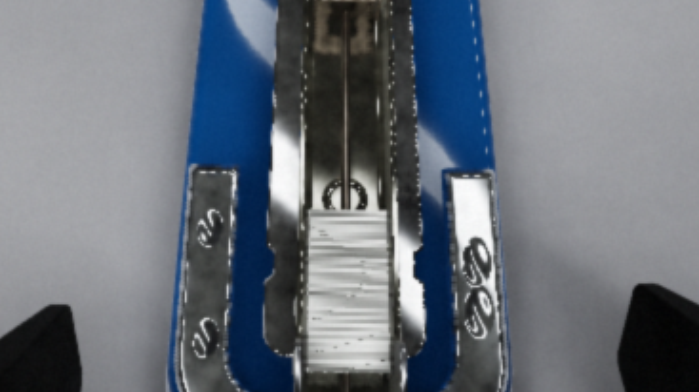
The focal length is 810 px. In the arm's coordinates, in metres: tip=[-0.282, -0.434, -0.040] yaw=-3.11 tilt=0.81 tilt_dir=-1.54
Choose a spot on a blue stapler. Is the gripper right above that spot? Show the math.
Blue stapler: pixel (370, 6)
Going straight down, the gripper lands at: (347, 332)
Gap right in the image: about 0.006 m
Gap up in the image: about 0.056 m
Image right, in the arm's axes = (cos(yaw), sin(yaw)) = (cos(-3.11), sin(-3.11)) = (-1.000, -0.032)
Image up, in the arm's axes = (-sin(yaw), cos(yaw)) = (0.032, -1.000)
Move = gap right * image right + gap up * image up = 0.006 * (-1.000, -0.032) + 0.056 * (0.032, -1.000) = (-0.004, -0.056) m
New position = tip + move = (-0.282, -0.434) + (-0.004, -0.056) = (-0.286, -0.490) m
Length of the move = sqrt((-0.004)^2 + (-0.056)^2) = 0.056 m
Lined up (within 0.02 m)? 0.056 >= 0.02, so no
